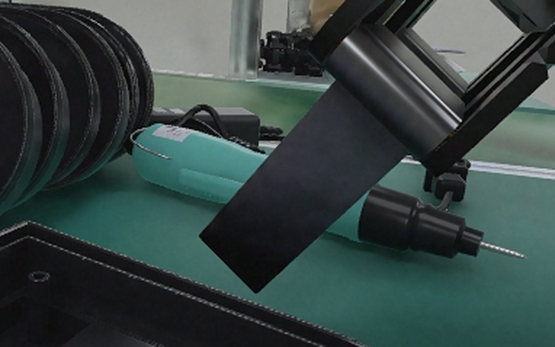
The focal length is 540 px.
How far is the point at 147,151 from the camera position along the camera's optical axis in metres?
0.351

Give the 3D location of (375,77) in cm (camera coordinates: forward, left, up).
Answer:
(10.1, -1.8, 1.7)

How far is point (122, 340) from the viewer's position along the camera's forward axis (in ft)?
0.591

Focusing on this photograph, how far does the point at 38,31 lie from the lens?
14.10 inches

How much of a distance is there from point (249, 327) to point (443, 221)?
0.480ft

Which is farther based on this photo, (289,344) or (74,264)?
(74,264)

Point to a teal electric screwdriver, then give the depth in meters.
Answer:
(202, 154), 0.341 meters

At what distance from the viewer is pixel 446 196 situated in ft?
1.269

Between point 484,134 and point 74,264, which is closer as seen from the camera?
point 484,134

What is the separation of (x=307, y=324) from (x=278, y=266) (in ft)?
0.115

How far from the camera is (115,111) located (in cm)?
37.2

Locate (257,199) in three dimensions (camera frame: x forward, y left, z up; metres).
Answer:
(0.143, 0.005, -0.007)

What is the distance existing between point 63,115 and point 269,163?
7.66 inches

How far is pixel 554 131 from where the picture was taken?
81.4 centimetres

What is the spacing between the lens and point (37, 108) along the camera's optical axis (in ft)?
0.920

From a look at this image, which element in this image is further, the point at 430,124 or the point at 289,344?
the point at 289,344

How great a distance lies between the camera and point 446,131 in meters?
0.099

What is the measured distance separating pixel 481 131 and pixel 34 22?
322 mm
